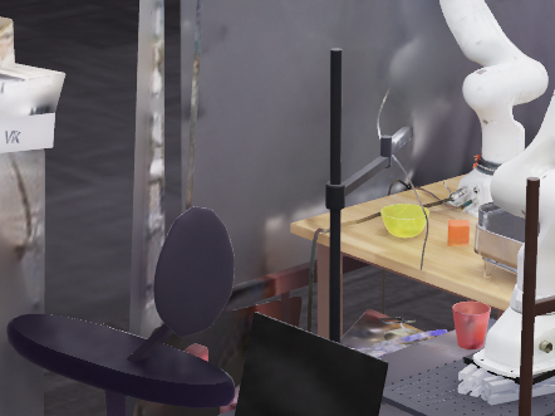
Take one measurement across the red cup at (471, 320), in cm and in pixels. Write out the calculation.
True span: about 10.8 cm
Endpoints: (471, 301), (471, 349)
Span in pixels = 349 - 301 = 48 px
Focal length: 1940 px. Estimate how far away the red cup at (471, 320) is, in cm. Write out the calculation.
Depth = focal length * true span / span in pixels = 1940 * 10.8 / 48 = 436.5 cm
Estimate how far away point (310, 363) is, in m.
3.577
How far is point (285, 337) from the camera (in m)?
3.623
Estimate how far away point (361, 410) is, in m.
3.488
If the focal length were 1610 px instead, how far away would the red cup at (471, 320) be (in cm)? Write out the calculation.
Depth = focal length * true span / span in pixels = 1610 * 10.8 / 48 = 362.2 cm
